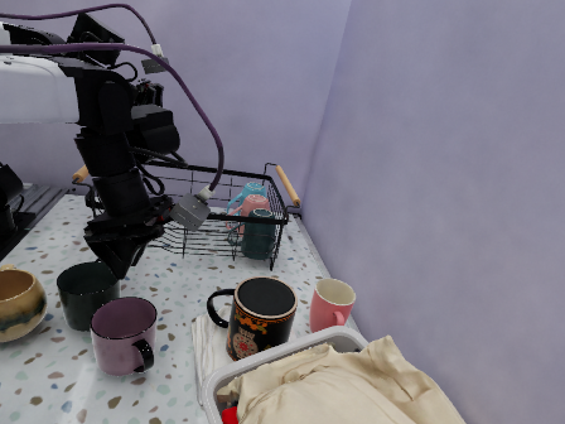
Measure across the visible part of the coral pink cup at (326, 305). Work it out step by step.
Real span ≈ 7.6 cm
Edge pixels: (311, 302), (350, 312)
Span in the image = √((350 − 311)² + (312 − 302)²) = 40 px
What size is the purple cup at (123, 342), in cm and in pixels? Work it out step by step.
Real span ≈ 11.8 cm
Edge pixels: (123, 296), (123, 375)
Span in the image = 375 − 296 = 79 px
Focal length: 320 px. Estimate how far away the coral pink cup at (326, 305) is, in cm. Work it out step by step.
Depth = focal length × real span / span in the image = 320 × 7.6 / 40 = 60.8 cm
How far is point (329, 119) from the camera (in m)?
0.978
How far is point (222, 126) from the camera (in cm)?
98.0
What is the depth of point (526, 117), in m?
0.383
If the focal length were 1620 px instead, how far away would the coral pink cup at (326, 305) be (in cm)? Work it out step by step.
Depth = focal length × real span / span in the image = 1620 × 7.6 / 40 = 307.8 cm
